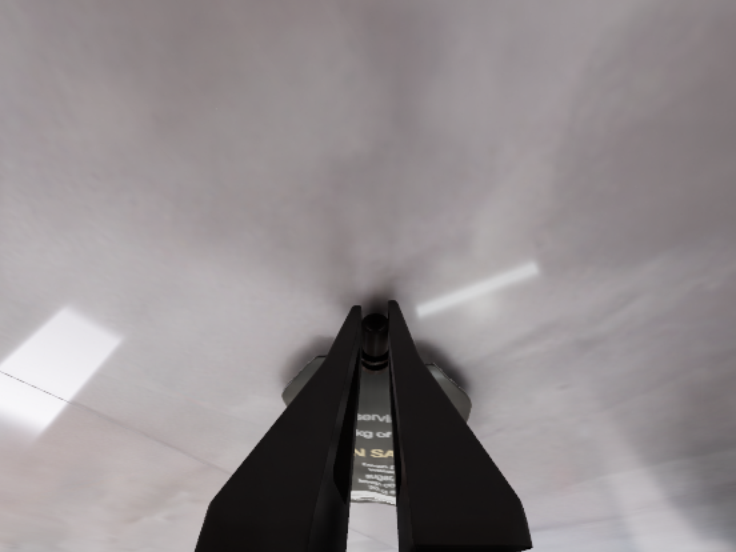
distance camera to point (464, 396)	148 mm
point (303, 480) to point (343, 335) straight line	47 mm
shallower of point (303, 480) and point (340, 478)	point (303, 480)
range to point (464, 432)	65 mm
